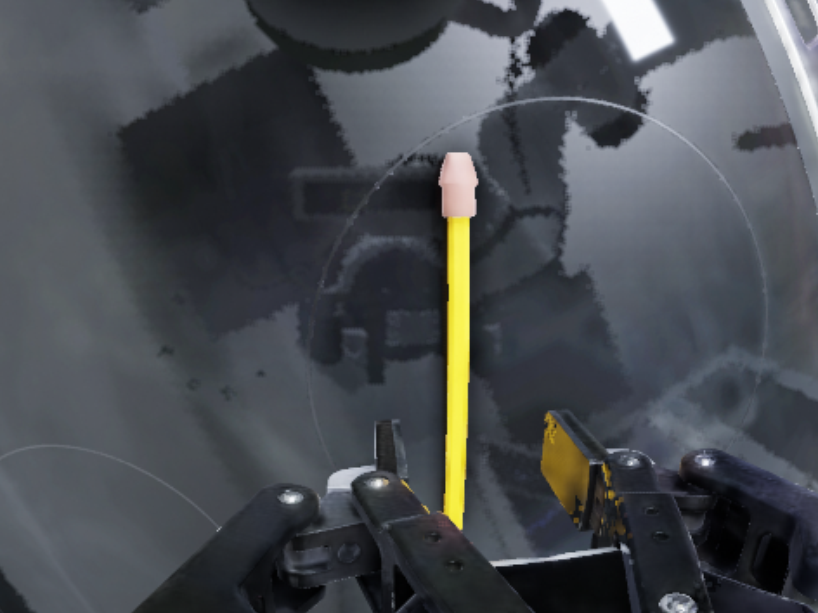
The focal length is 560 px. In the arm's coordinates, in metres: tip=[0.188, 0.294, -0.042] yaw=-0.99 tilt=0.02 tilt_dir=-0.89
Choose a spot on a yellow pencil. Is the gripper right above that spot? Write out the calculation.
Yellow pencil: pixel (458, 180)
Spot straight below the gripper: (451, 402)
Error right in the image: about 0.001 m
Error up in the image: about 0.080 m
Image right, in the arm's axes = (cos(yaw), sin(yaw)) = (cos(-0.99), sin(-0.99)) = (0.549, -0.836)
Image up, in the arm's axes = (-sin(yaw), cos(yaw)) = (0.836, 0.549)
Move = error right * image right + error up * image up = 0.001 * (0.549, -0.836) + 0.080 * (0.836, 0.549) = (0.067, 0.043) m
Target = tip + move = (0.188, 0.294) + (0.067, 0.043) = (0.255, 0.337) m
Length of the move = sqrt(0.067^2 + 0.043^2) = 0.080 m
Lined up (within 0.02 m)? 0.080 >= 0.02, so no
